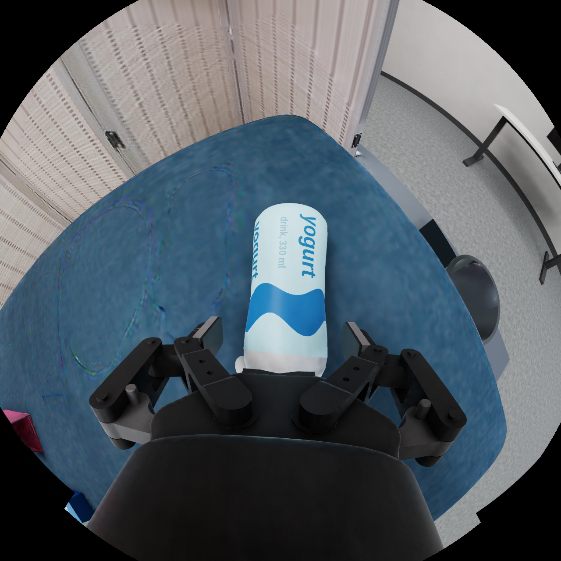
**Question:** How much more distant from the viewpoint is the spot at pixel (189, 293) than the spot at pixel (410, 376)? In centimetres, please. Format: JSON
**Answer:** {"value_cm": 13.3}

**Question:** Find which of the spot at pixel (240, 490) and the spot at pixel (410, 464) lies farther from the camera. Format: JSON
**Answer:** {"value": "spot at pixel (410, 464)"}

**Question:** What distance separates the spot at pixel (391, 276) from the camera? In centimetres, please. Format: JSON
**Answer:** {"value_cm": 21.8}

**Question:** From where the camera stands, is the spot at pixel (363, 407) or the spot at pixel (295, 251) closer? Format: JSON
**Answer:** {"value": "spot at pixel (363, 407)"}

**Question:** What is the true 3D distance from the spot at pixel (295, 251) to the spot at pixel (363, 407)? In centimetres, please. Format: JSON
**Answer:** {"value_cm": 11.8}

**Question:** What's the distance between the spot at pixel (189, 293) and the spot at pixel (240, 490)? In centimetres, please. Format: JSON
**Answer:** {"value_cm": 21.6}

